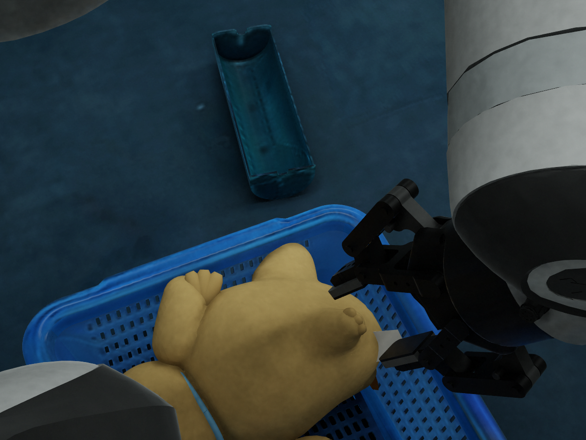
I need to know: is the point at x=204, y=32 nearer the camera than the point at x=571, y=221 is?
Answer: No
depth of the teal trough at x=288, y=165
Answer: The range from the camera to the teal trough at x=288, y=165 is 0.81 metres.
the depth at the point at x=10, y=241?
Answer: Seen from the camera, the point at x=10, y=241 lies at a depth of 0.76 metres.
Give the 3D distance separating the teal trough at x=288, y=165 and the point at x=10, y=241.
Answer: As the crow flies, the teal trough at x=288, y=165 to the point at x=10, y=241 is 0.25 metres.
